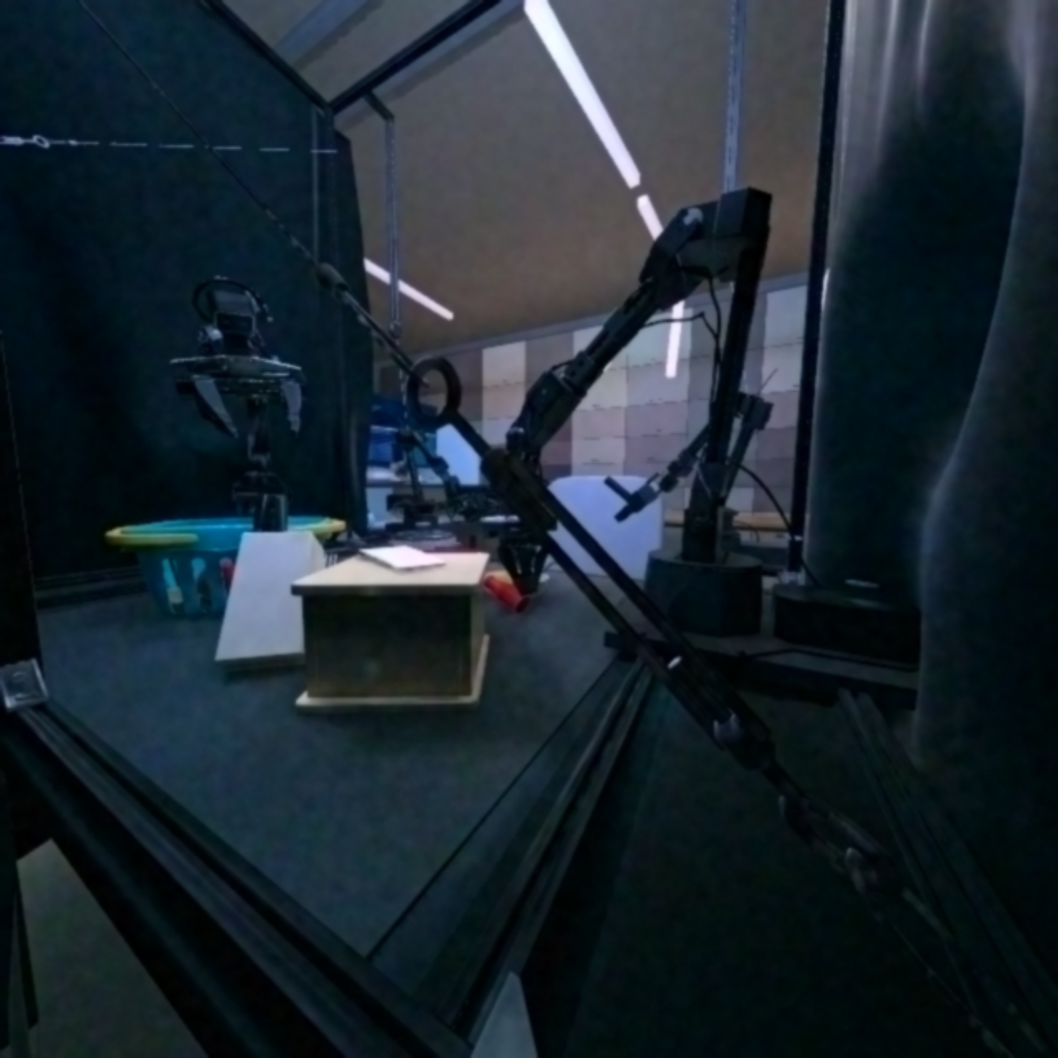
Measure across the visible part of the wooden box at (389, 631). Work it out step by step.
Actual size ≈ 15.7 cm
Endpoints: (304, 633), (484, 630)
Size in pixels = √((484 − 304)² + (633 − 630)²) = 180 px
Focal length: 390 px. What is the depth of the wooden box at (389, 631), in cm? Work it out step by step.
Depth = focal length × actual size / size in pixels = 390 × 15.7 / 180 = 34.0 cm
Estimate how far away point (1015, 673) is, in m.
0.15
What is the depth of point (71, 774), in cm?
22.8
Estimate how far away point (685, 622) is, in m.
0.41
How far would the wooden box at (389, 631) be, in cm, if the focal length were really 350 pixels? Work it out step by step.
Depth = focal length × actual size / size in pixels = 350 × 15.7 / 180 = 30.5 cm
